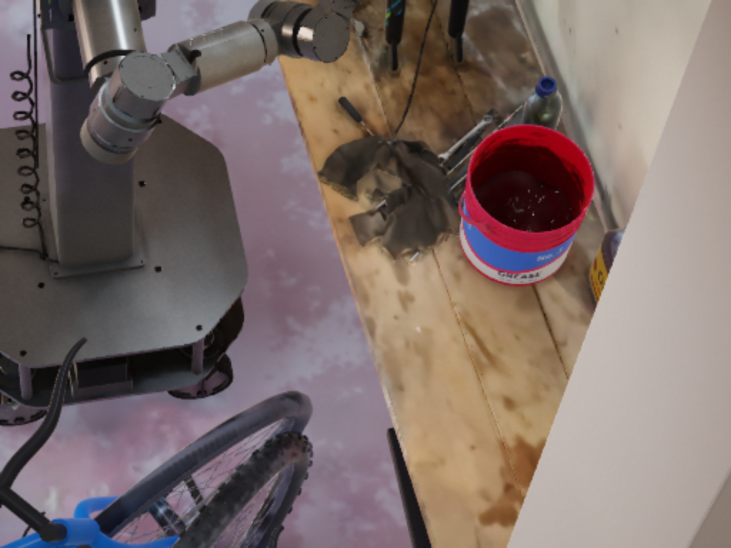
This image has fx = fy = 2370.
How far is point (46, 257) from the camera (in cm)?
441.2
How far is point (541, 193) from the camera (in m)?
3.867
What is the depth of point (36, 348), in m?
4.329
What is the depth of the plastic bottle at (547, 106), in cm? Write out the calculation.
Real size ≈ 5.8 cm
Edge pixels: (526, 103), (562, 109)
Apparent size = √((562 - 526)² + (109 - 103)²) = 36 px
Distance = focal length × real size / apparent size = 2370 × 5.8 / 36 = 381.8 cm
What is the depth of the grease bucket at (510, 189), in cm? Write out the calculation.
Real size ≈ 26.2 cm
Edge pixels: (496, 282), (547, 128)
Apparent size = √((547 - 496)² + (282 - 128)²) = 162 px
Distance = focal length × real size / apparent size = 2370 × 26.2 / 162 = 383.3 cm
